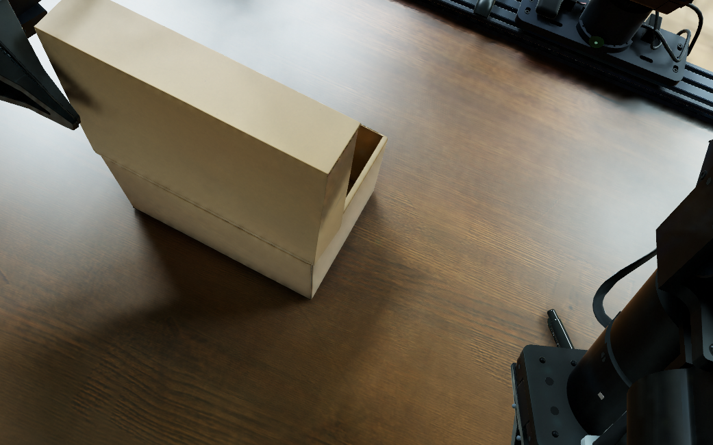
What is the depth value of the brown cardboard container near 239,146 (inches)? Answer in a sentence.
From the viewpoint of this photo, the brown cardboard container near 239,146 is 13.9in away.
Nearer to camera: the spot at 596,217, or the spot at 301,392? Answer in a sentence.
Looking at the spot at 596,217 and the spot at 301,392, the camera sits closer to the spot at 301,392.
What's the camera's distance to the spot at 120,346 (inches)? Answer in a sentence.
From the viewpoint of this photo, the spot at 120,346 is 20.2in away.
